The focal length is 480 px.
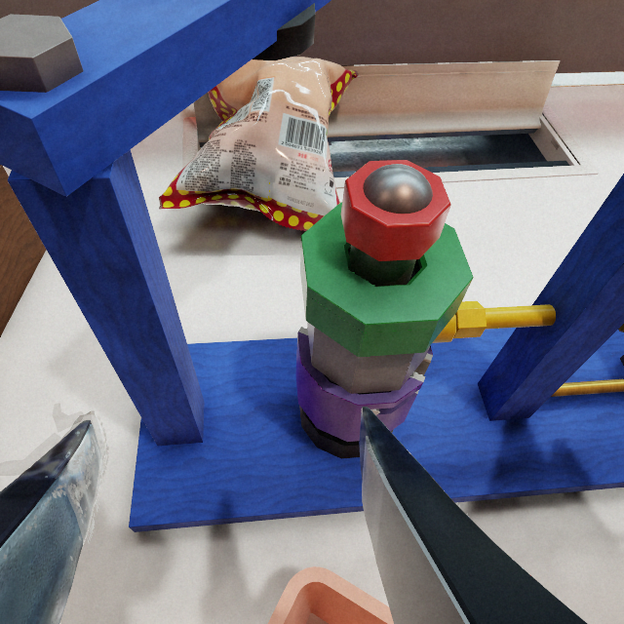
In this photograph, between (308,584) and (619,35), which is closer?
(308,584)

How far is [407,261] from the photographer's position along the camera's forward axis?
171mm

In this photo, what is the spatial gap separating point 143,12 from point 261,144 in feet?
0.72

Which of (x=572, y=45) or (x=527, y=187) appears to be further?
(x=572, y=45)

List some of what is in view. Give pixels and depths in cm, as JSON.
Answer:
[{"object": "hatch cover", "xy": [521, 87], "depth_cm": 50.8}, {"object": "red-topped cylinder", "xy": [390, 243], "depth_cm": 15.5}]

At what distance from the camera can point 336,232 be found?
0.19 m

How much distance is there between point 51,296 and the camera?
0.35m

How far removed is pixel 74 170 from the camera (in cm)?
12.1

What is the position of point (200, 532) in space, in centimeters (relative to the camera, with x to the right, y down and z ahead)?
(-6.1, 12.2, 26.7)

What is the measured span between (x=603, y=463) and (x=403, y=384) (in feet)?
0.52

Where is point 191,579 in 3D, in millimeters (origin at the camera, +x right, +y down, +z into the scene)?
(-63, 140, 253)

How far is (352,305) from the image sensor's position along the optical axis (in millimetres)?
170

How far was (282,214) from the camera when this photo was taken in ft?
1.24

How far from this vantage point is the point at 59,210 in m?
0.14

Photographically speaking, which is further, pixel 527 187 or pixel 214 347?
pixel 527 187

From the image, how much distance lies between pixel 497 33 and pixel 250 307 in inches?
15.54

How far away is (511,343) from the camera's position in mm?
268

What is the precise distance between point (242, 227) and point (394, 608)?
0.35 meters
